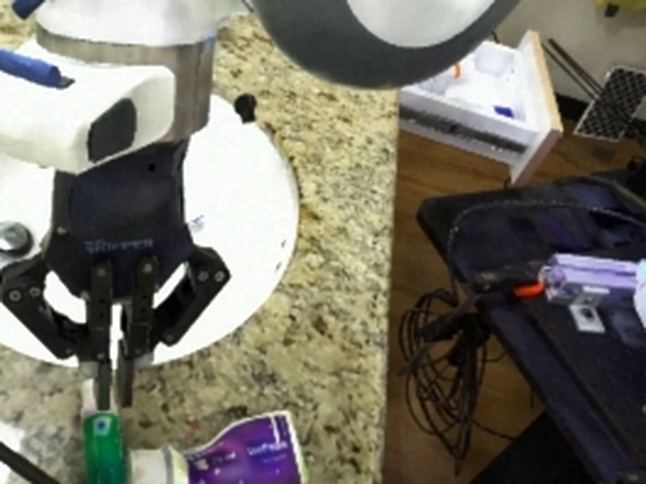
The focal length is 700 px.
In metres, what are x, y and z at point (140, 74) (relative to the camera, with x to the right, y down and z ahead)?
(-0.079, -0.073, 0.291)

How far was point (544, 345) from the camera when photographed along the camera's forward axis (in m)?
0.864

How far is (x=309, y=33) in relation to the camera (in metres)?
0.238

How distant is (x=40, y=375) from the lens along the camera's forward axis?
506mm

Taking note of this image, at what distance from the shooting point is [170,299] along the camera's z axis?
423 millimetres

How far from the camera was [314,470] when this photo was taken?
0.533m

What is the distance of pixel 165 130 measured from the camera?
0.312 metres

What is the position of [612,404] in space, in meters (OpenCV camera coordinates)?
(0.302, 0.168, 0.820)

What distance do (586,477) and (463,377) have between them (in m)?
0.167

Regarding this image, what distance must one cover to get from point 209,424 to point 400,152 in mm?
1820

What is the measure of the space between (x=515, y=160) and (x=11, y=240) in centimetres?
76.1

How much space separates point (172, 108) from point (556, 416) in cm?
63.6

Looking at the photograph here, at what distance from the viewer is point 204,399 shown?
0.539m

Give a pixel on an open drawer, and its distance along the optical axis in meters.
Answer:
(429,116), 1.085 meters

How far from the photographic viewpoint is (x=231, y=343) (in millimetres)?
580

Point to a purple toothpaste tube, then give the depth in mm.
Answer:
[258, 455], 501 mm
